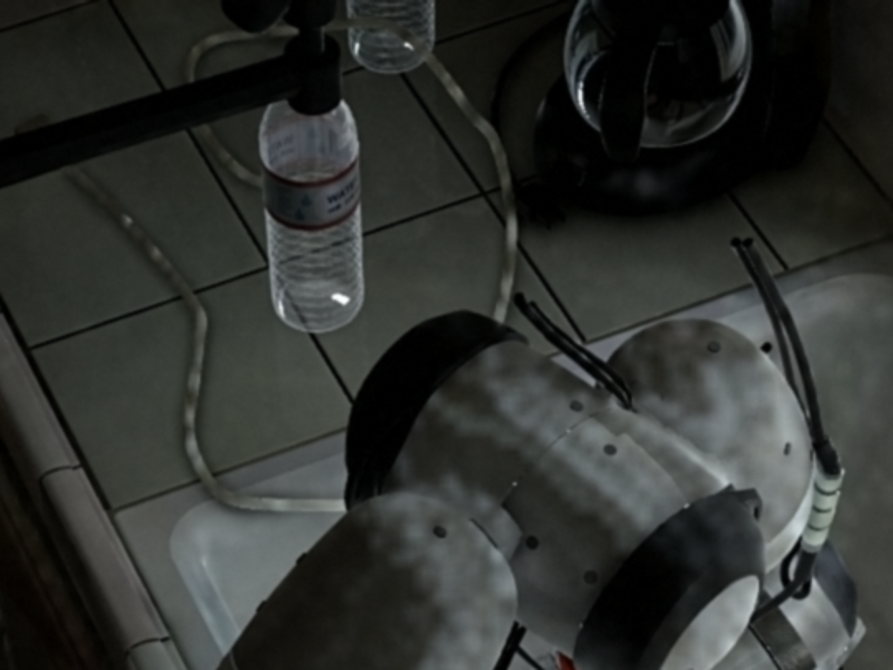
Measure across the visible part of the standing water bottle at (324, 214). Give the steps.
Physical span ≈ 6.0 cm
Endpoints: (266, 217), (360, 213)
Span in pixels = √((360 − 266)² + (217 − 213)²) = 94 px
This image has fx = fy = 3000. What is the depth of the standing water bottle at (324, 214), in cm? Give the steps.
Distance = focal length × physical span ÷ span in pixels = 3000 × 6.0 ÷ 94 = 191.5 cm
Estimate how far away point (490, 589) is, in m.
1.338
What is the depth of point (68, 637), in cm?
217.1
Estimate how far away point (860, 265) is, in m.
1.982
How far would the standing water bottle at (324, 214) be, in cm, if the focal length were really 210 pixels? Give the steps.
Distance = focal length × physical span ÷ span in pixels = 210 × 6.0 ÷ 94 = 13.4 cm
